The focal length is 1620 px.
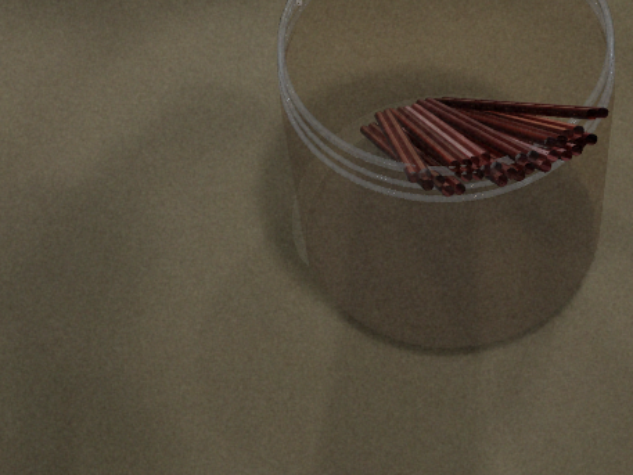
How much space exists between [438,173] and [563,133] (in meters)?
0.035

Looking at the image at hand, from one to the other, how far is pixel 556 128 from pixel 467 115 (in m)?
0.081

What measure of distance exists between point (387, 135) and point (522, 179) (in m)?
0.078

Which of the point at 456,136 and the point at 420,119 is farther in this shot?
the point at 420,119

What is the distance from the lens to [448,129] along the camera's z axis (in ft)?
1.467

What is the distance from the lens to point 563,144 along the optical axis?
1.296ft

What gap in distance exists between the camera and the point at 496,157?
0.416 metres

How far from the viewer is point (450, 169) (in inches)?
15.67

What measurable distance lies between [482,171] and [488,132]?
1.68 inches

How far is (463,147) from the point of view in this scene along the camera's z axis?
41.1 cm

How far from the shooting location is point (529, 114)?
43.5 centimetres

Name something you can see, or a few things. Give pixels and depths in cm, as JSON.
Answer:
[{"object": "red straw", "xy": [439, 146], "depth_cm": 42.3}, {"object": "red straws", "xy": [553, 123], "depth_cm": 41.1}]

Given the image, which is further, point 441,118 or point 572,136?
point 441,118

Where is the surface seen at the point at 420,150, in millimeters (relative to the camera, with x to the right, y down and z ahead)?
(29, -24, 451)

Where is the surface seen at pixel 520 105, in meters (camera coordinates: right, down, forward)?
(0.056, -0.036, 0.441)

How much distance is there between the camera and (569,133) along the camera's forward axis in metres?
0.396

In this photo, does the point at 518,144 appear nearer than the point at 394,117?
Yes

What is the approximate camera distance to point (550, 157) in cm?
39.7
